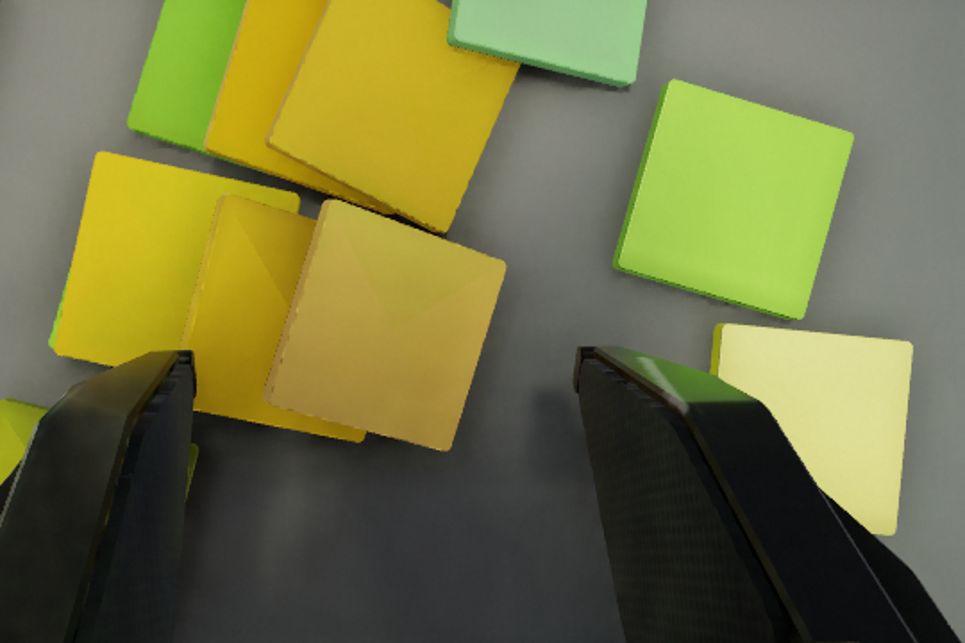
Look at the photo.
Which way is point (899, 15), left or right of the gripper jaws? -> right
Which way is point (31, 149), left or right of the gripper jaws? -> left
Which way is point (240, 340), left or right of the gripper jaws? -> left
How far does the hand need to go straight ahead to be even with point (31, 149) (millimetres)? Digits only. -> 36
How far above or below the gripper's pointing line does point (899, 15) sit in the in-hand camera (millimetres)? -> up 28
